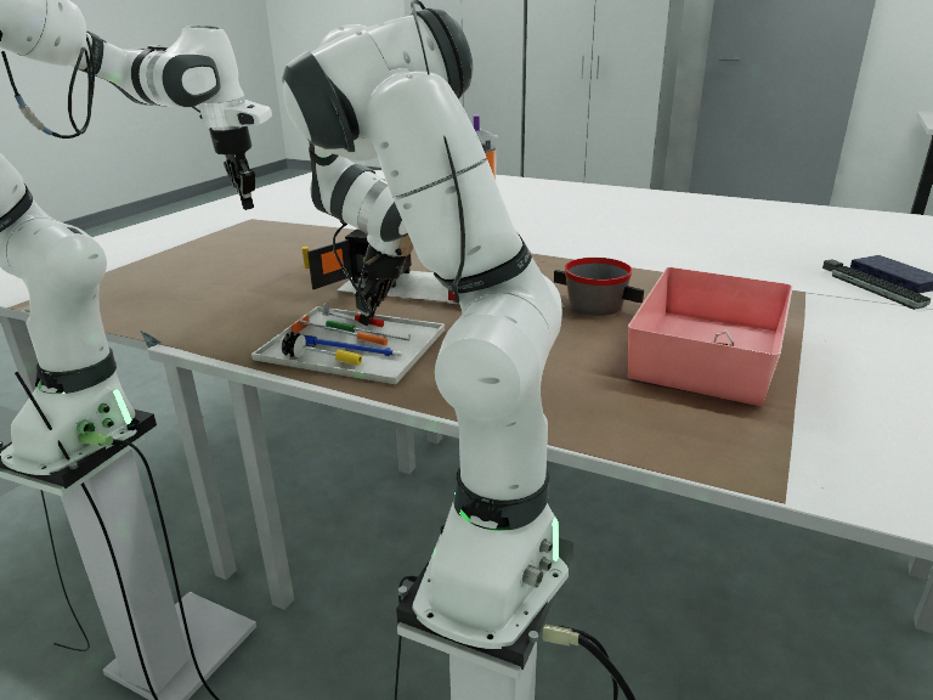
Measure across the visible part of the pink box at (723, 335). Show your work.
Physical size ≈ 24.1 cm
Endpoints: (633, 319), (782, 346)
Apparent size = √((782 − 633)² + (346 − 319)²) = 151 px
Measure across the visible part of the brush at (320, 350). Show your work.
Physical size ≈ 15.7 cm
Endpoints: (280, 342), (361, 358)
Apparent size = √((361 − 280)² + (358 − 342)²) = 83 px
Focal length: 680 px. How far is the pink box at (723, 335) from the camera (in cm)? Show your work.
Depth = focal length × physical size ÷ apparent size = 680 × 24.1 ÷ 151 = 108.5 cm
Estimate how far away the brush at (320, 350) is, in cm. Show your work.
Depth = focal length × physical size ÷ apparent size = 680 × 15.7 ÷ 83 = 128.6 cm
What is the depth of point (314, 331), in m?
1.364
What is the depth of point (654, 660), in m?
1.548
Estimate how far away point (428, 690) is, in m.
1.488
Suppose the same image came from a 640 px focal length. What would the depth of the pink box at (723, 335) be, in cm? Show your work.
Depth = focal length × physical size ÷ apparent size = 640 × 24.1 ÷ 151 = 102.1 cm
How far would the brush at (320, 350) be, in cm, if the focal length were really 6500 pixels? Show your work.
Depth = focal length × physical size ÷ apparent size = 6500 × 15.7 ÷ 83 = 1229.5 cm
